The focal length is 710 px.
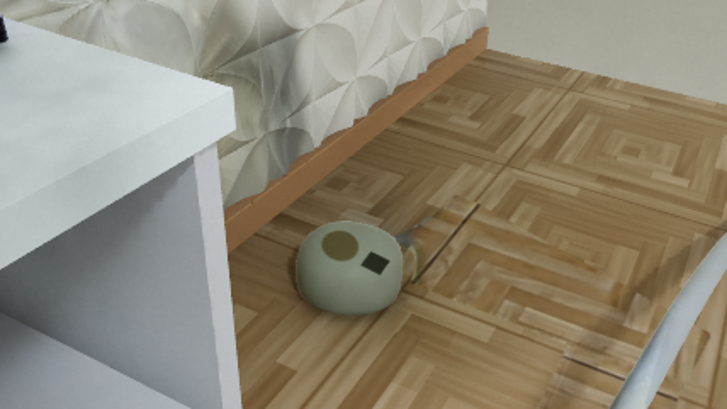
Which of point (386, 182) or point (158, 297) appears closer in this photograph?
point (158, 297)

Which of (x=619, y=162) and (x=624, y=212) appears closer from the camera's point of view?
(x=624, y=212)

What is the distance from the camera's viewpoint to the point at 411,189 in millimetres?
1318

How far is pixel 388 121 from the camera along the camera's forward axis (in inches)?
59.76

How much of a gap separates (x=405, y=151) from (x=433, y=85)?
319 mm

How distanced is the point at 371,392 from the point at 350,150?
609 millimetres

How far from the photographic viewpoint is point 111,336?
513mm

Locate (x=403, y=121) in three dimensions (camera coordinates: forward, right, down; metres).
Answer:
(1.554, 0.089, -0.184)

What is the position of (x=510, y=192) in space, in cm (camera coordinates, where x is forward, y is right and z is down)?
(131.7, 27.8, -2.2)

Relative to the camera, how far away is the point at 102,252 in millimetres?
465

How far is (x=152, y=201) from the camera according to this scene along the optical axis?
0.413m

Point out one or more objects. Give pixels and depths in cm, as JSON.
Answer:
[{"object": "pale green rounded ornament", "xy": [367, 280], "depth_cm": 99.8}]

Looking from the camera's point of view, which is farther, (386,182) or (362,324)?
(386,182)

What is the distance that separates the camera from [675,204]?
1.297 metres

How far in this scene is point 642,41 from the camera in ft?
5.652

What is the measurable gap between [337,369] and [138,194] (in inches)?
22.67

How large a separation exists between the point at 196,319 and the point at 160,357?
64mm

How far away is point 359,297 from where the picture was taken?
1.000 meters
